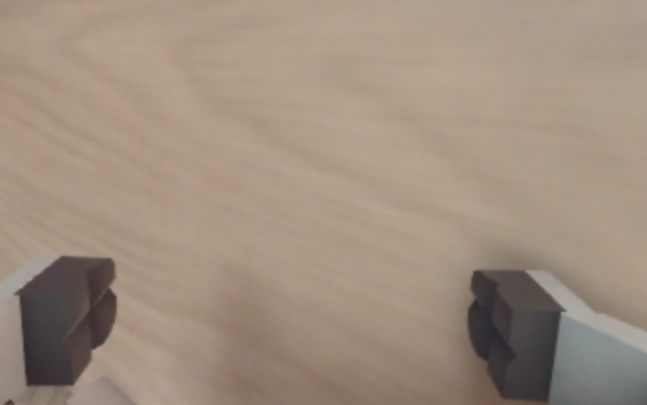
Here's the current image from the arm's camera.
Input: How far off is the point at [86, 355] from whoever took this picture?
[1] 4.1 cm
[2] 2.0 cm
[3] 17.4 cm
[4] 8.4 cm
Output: 4
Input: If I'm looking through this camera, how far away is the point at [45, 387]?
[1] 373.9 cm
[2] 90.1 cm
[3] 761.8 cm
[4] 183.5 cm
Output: 2
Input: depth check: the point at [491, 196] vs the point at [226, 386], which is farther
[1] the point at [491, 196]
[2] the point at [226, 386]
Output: 2
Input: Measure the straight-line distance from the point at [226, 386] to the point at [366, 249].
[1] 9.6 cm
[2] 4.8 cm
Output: 1
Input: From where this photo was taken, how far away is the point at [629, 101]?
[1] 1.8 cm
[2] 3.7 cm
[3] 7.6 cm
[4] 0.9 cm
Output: 3
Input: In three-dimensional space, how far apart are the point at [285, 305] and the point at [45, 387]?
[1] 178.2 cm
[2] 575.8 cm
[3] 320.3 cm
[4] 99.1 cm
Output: 4
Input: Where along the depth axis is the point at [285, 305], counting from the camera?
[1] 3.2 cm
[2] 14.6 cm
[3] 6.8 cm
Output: 2
